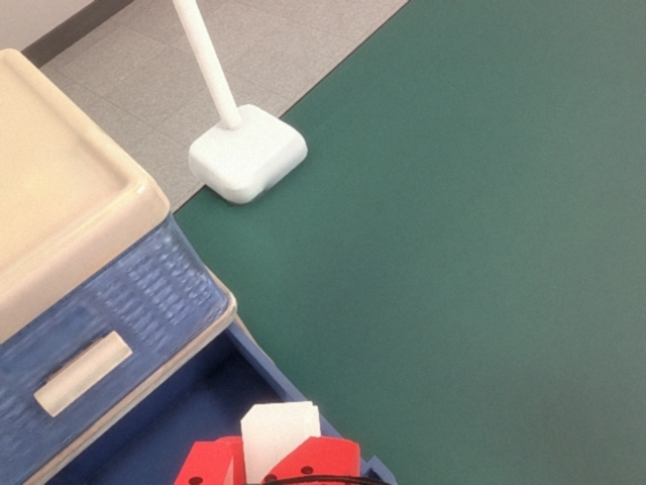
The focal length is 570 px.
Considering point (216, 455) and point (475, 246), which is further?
point (475, 246)

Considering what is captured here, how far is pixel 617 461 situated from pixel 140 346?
0.23 m

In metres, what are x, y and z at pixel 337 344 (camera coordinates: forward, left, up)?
(0.335, -0.009, -0.060)

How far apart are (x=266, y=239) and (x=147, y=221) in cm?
19.0

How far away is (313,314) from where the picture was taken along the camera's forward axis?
350 mm

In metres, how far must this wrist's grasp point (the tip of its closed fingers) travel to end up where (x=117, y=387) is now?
0.10

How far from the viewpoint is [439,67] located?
461 mm

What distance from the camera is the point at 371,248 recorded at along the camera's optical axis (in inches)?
14.57

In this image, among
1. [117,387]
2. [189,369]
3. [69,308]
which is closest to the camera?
[69,308]

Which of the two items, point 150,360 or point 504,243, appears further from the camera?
point 504,243

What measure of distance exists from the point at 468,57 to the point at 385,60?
0.07 metres

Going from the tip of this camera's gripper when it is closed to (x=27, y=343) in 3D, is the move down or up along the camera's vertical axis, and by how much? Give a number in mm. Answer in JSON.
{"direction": "up", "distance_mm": 29}

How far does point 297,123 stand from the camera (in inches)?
17.97

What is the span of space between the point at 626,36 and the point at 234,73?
4.932ft

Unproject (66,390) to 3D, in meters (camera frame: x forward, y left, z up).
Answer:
(0.208, 0.094, -0.054)

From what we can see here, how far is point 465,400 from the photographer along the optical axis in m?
0.30

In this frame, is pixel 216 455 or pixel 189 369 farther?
pixel 189 369

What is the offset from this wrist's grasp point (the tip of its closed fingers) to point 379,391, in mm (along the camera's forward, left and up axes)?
(136, -38, -18)

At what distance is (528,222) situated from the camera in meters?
0.36

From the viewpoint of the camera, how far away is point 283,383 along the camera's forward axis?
24.4cm

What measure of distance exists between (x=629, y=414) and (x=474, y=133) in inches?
8.39

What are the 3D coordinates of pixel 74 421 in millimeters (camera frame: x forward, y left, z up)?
(236, 103, -74)

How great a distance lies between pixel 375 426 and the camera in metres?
0.30

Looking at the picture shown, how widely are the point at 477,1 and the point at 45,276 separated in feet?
1.47

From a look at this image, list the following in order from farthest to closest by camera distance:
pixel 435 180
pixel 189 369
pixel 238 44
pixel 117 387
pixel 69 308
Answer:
pixel 238 44
pixel 435 180
pixel 189 369
pixel 117 387
pixel 69 308

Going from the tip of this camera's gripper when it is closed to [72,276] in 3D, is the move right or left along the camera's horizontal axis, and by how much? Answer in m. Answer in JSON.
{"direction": "left", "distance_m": 0.078}

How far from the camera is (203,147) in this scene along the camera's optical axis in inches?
16.91
